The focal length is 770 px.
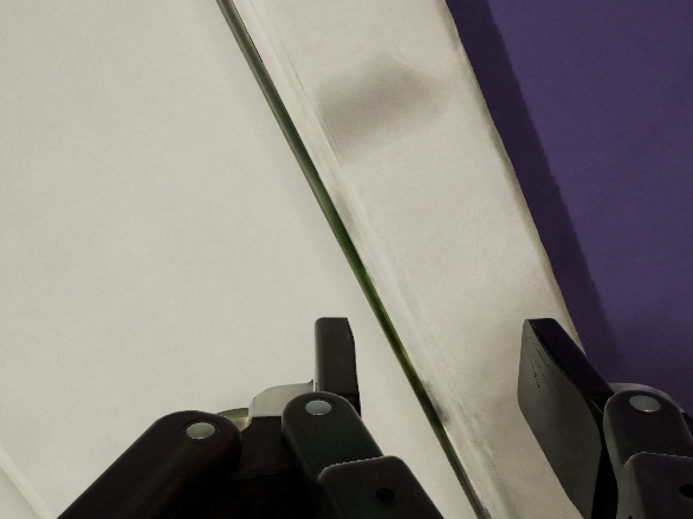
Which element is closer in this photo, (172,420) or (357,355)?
(172,420)

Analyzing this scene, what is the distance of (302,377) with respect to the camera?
23.6 cm

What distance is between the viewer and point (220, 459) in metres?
0.111

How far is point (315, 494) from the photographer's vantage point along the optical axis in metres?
0.104

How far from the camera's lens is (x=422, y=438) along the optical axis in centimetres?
24.7

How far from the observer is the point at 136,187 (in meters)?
0.212

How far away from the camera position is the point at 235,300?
0.742 feet

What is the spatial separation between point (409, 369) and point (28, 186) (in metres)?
0.122

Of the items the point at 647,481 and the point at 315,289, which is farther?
the point at 315,289

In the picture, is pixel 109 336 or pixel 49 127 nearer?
pixel 49 127

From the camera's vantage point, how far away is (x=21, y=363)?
0.228 metres

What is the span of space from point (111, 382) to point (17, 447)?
0.123 ft

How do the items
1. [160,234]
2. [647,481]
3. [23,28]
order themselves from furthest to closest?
[160,234] → [23,28] → [647,481]

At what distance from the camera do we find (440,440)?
24.8 cm

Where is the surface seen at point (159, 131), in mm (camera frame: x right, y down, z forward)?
(-51, -34, 207)

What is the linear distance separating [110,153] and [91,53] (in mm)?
26

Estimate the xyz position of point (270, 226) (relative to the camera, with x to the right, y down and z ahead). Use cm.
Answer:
(-2.2, -0.9, 21.9)

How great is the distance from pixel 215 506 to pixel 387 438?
0.138 m

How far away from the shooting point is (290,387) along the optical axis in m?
0.140

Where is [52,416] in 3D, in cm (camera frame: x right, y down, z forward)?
(-8.9, 4.8, 23.5)

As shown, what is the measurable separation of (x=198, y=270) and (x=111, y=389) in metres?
0.047

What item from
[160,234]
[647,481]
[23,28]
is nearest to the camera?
[647,481]

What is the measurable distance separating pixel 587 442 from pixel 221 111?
0.418 feet
